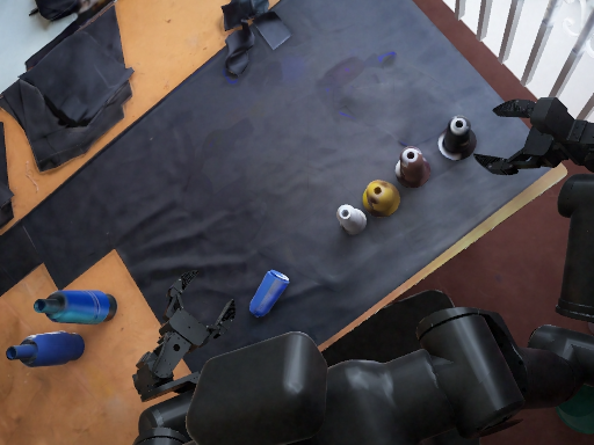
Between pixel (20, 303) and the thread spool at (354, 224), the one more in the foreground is the thread spool at (354, 224).
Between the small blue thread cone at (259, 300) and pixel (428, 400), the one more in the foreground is pixel (428, 400).
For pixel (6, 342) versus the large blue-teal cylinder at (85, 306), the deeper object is pixel (6, 342).
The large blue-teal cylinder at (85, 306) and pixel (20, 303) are 0.31 m apart.
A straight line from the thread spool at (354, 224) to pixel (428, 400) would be 0.57 m long.
